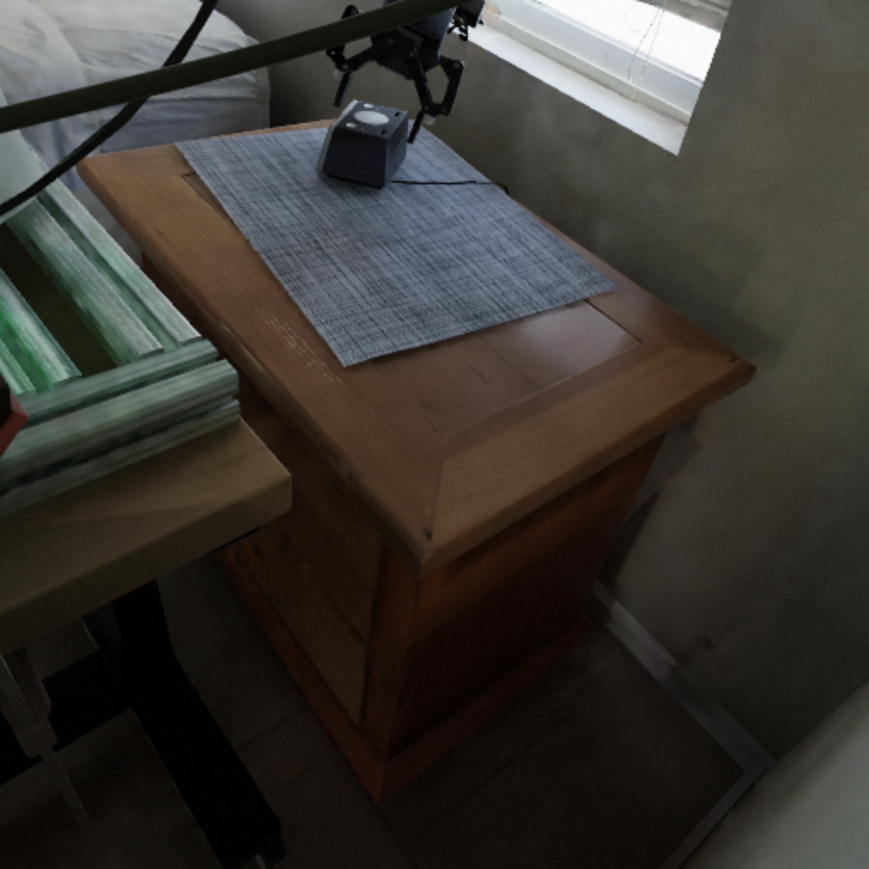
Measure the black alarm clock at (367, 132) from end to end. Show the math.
True size ≈ 10.2 cm
Edge pixels: (355, 184), (375, 104)
Size in pixels = √((375 − 355)² + (184 − 104)²) = 82 px
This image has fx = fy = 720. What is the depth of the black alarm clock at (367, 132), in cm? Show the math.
Depth = focal length × true size / size in pixels = 720 × 10.2 / 82 = 89.6 cm
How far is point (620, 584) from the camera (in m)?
1.15
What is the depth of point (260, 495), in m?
0.40
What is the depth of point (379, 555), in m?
0.64
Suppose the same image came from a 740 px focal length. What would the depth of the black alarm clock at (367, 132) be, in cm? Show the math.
Depth = focal length × true size / size in pixels = 740 × 10.2 / 82 = 92.0 cm
